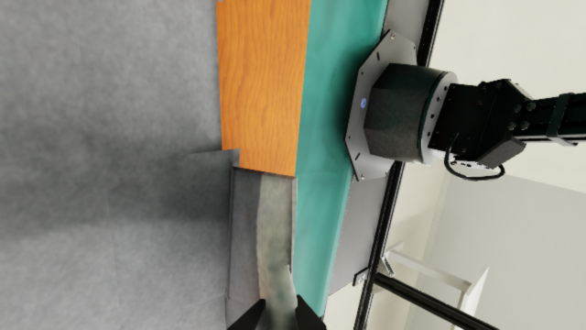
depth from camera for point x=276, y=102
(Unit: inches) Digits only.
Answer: 8.6
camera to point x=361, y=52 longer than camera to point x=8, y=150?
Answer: yes
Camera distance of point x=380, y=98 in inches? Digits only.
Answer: 16.8
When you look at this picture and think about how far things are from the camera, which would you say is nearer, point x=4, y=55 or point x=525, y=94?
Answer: point x=4, y=55
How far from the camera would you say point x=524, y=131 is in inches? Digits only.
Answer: 13.3
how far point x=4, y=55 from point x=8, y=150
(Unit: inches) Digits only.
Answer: 1.2
